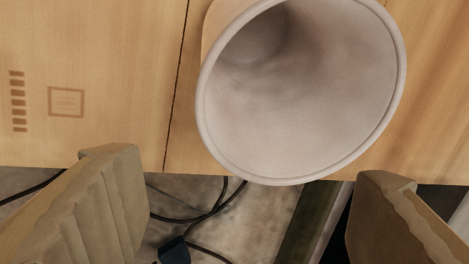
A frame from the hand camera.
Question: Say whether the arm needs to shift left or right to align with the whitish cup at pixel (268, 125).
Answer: right

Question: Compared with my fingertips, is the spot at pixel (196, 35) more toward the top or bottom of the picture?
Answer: top

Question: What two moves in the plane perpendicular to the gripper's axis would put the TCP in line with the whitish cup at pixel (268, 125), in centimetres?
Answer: right 1.2 cm, down 4.7 cm

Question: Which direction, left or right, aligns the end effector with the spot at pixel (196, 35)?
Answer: left

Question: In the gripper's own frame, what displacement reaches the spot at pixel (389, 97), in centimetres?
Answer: right 7.2 cm, down 1.3 cm, forward 8.4 cm

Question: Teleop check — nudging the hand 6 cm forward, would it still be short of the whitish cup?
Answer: yes

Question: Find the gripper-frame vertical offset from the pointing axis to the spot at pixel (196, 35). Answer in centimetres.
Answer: down 1.1 cm

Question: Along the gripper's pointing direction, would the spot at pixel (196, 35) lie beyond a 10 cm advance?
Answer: yes

